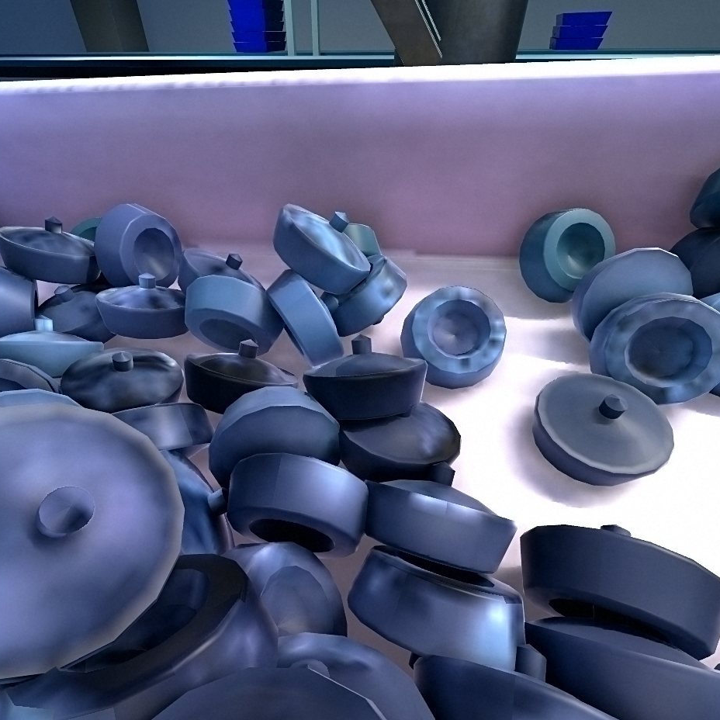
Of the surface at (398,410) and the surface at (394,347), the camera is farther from the surface at (394,347).
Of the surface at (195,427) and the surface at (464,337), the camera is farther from the surface at (464,337).
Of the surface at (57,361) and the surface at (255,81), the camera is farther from the surface at (255,81).
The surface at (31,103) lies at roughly 0.130 m from the camera.
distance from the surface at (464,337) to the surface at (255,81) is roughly 0.096 m
